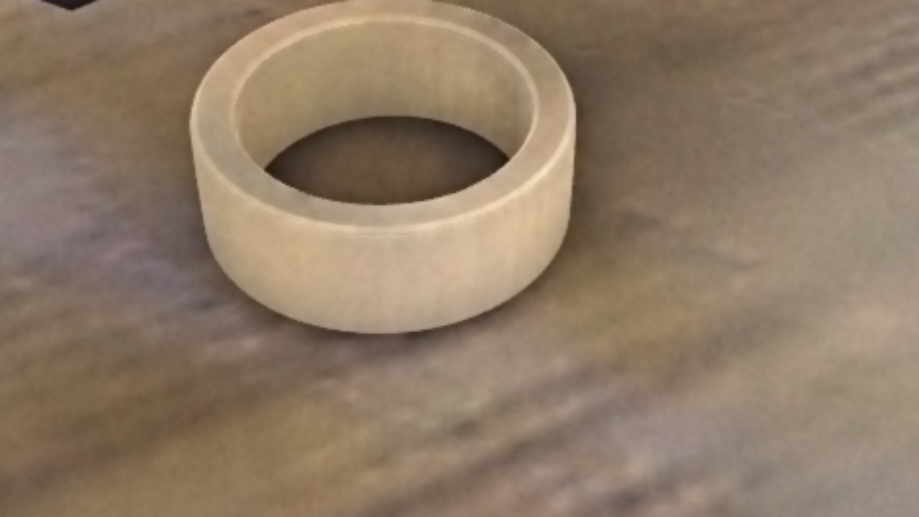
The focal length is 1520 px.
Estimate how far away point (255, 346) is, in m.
0.16
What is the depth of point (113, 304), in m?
0.16
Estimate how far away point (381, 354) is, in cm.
15.8
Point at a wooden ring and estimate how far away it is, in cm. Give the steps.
Location: (312, 267)
Edges: (195, 165), (573, 165)
Size in the image = 573 - 195 = 378 px
Physical size: about 3.9 cm
Depth = focal length * physical size / size in the image = 1520 * 3.9 / 378 = 15.7 cm
